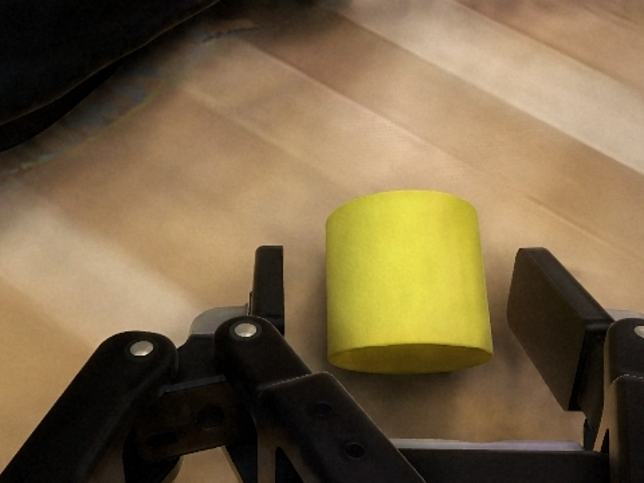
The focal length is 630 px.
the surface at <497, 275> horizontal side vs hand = right
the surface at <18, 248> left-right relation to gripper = left
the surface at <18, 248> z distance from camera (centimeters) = 18.2
